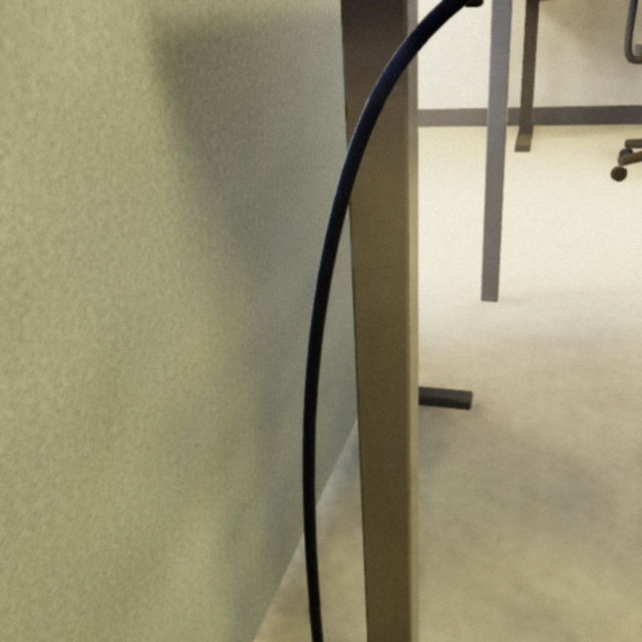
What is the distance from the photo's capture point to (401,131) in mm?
437

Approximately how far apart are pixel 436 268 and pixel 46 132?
164.8 centimetres

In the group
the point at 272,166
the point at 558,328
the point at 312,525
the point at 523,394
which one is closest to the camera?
the point at 312,525

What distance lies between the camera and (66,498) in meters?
0.431

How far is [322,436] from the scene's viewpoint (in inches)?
41.17

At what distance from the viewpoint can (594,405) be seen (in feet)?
4.092

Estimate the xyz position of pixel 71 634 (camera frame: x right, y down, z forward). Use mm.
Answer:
(-164, 207, 466)

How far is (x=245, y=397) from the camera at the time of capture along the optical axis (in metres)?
0.729

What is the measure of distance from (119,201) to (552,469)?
2.841 ft

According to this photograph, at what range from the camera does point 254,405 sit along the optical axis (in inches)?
30.00

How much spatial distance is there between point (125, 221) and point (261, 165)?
23.8 centimetres

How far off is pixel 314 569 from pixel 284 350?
18.82 inches

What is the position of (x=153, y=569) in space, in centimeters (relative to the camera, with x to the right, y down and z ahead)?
(-13.6, 20.3, 57.8)

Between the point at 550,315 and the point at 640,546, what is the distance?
0.755 meters

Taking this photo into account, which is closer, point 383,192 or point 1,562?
point 1,562

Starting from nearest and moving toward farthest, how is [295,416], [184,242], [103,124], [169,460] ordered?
[103,124] → [184,242] → [169,460] → [295,416]

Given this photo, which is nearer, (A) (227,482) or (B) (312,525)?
(B) (312,525)

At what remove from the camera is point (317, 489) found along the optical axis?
1.038 m

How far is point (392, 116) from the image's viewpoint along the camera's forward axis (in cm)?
43.5

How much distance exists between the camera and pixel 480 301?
5.596 feet

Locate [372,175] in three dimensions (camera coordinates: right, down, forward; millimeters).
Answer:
(33, -94, 453)

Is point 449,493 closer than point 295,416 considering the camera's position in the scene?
No

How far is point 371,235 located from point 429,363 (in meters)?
0.986
